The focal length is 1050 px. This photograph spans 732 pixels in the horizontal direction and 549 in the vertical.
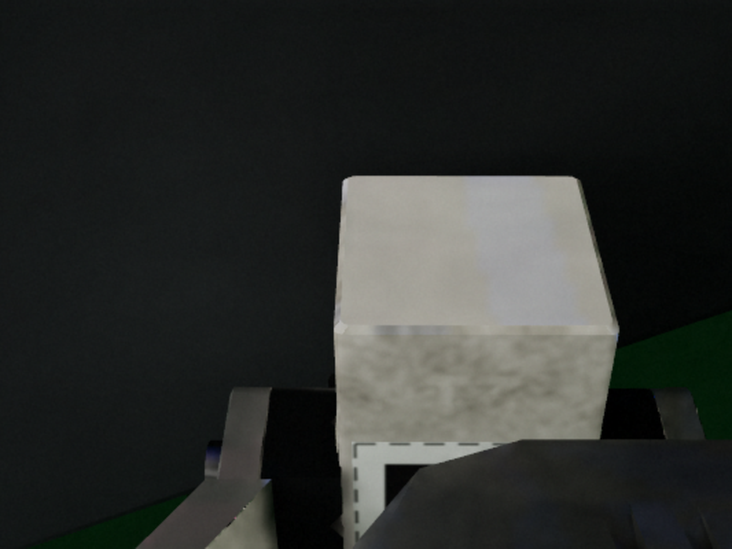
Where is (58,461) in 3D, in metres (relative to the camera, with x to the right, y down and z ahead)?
(-0.061, 0.037, 0.211)

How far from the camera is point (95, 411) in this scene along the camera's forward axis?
20.2cm

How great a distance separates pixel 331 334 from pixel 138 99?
0.055 meters

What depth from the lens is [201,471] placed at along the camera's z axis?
21.2cm

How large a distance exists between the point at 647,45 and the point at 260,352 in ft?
0.282

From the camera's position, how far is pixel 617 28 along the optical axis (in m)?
0.152

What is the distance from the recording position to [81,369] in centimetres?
19.5

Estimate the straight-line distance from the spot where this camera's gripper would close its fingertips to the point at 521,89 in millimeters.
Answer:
51

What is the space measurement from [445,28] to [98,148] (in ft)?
0.188

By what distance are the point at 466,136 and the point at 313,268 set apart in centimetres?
3.6

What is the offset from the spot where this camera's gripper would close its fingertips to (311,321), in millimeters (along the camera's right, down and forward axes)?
(-22, -11, 46)

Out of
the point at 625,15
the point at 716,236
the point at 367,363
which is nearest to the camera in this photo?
the point at 367,363

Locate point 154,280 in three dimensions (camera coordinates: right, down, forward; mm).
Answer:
(-36, 1, 182)

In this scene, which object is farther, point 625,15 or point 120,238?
point 120,238

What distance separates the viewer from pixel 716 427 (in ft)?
1.635

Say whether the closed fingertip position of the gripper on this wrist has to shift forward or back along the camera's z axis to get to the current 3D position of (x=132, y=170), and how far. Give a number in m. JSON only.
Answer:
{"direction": "forward", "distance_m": 0.027}

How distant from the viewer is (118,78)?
15.8cm

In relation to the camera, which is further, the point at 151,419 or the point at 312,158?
the point at 151,419

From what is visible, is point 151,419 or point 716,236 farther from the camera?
point 151,419

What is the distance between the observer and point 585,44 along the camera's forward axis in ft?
0.503

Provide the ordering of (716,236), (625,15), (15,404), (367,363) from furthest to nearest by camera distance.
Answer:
(15,404) > (716,236) > (625,15) > (367,363)

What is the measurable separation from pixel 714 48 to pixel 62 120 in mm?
98

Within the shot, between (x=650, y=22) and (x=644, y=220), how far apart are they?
0.035 meters

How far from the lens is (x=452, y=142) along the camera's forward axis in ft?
0.537

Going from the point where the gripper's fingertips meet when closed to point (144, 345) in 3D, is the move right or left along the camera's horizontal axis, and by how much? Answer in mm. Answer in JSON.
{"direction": "left", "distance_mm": 52}

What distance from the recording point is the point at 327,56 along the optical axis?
0.155m

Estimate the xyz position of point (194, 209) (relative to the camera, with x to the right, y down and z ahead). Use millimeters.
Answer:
(-28, -11, 172)
